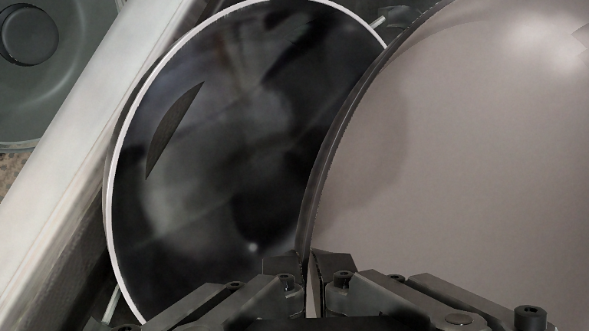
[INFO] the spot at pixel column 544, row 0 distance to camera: 272 millimetres
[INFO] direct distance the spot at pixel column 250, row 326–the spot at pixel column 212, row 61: 275 millimetres
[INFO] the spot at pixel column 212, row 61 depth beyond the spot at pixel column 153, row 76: 89 millimetres
